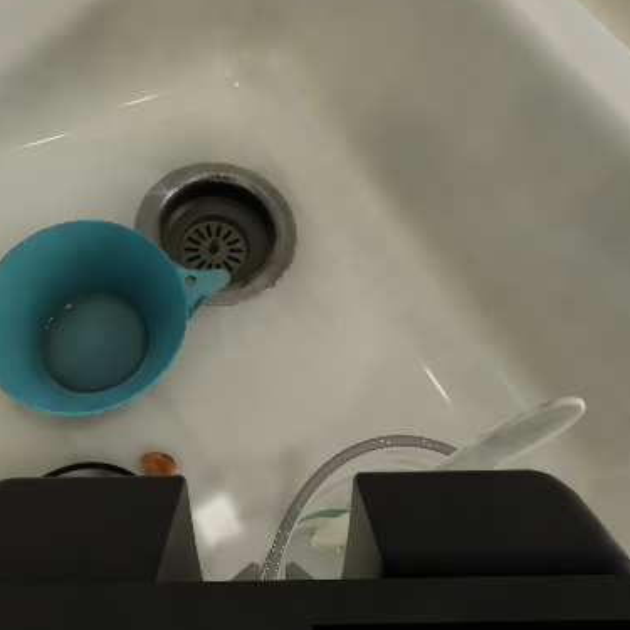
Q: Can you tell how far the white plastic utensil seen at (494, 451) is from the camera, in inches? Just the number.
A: 5.9
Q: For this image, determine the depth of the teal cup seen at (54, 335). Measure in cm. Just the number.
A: 27.0
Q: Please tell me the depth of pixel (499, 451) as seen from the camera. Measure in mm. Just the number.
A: 149
